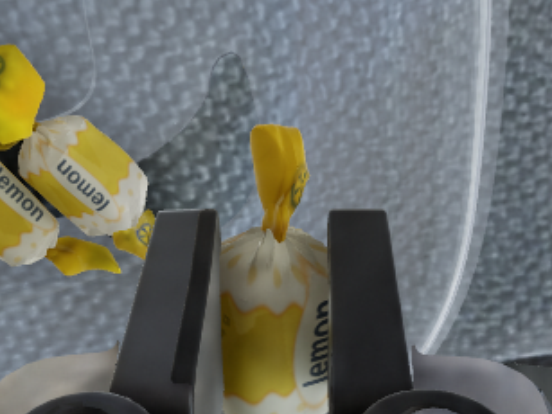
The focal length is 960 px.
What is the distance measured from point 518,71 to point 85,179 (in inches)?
3.92

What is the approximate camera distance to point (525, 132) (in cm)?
22.1

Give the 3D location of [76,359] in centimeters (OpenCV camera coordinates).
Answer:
(-1.8, 1.4, 8.9)

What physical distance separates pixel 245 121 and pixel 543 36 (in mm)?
70

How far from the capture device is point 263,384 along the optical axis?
0.112m

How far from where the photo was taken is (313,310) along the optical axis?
10.9 cm

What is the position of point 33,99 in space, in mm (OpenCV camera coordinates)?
(-47, -21, 188)

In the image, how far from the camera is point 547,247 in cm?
22.9

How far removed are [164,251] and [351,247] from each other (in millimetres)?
20

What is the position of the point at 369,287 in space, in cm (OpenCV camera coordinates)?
(0.9, 0.8, 9.4)

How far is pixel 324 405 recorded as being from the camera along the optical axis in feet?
0.384

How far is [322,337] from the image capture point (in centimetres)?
11.1

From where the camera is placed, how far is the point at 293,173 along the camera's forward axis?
0.107m

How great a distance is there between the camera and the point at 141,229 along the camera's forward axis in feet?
0.644

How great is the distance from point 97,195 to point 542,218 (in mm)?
105

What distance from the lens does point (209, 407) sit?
0.094 meters
